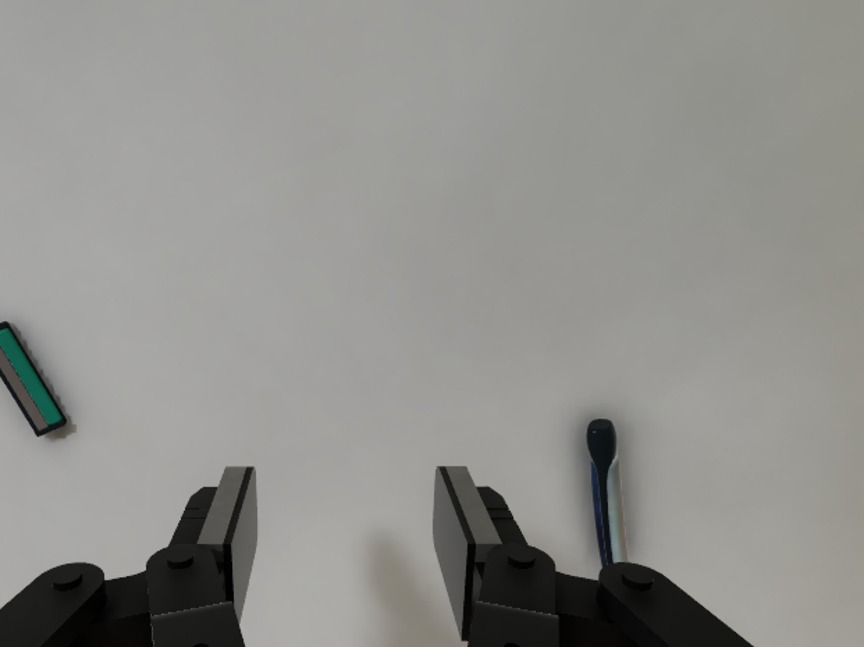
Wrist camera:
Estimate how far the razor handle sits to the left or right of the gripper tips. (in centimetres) Right: 9.2 cm.
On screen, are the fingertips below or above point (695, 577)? Above.
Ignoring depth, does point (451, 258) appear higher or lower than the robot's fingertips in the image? Higher.
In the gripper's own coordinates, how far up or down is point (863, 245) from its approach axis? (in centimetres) Up: 5.4 cm.
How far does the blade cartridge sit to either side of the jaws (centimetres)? Left: 10.2 cm.
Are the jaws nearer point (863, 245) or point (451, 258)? Point (451, 258).
